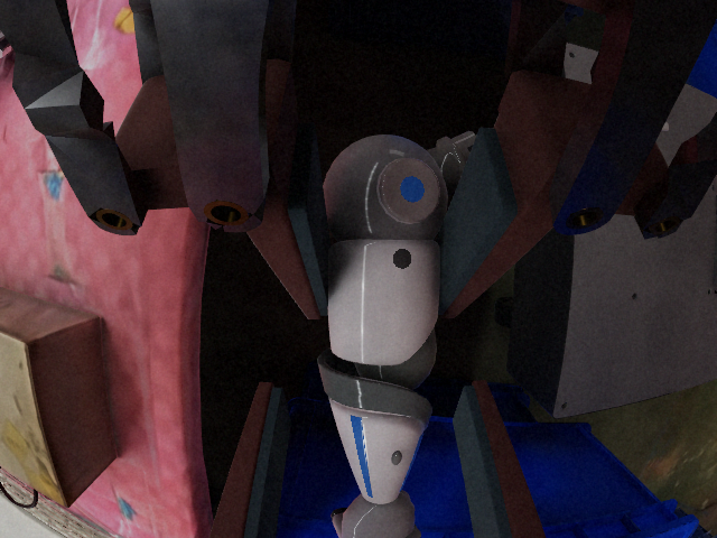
Tell me the distance from the viewpoint to the spot at (142, 466).

163 millimetres.

Quick one: the spot at (307, 12) or the spot at (612, 297), which is farther out from the camera?

The spot at (307, 12).

As seen in the photo, which lies farther from the camera: the spot at (340, 348) or the spot at (440, 442)?

The spot at (440, 442).

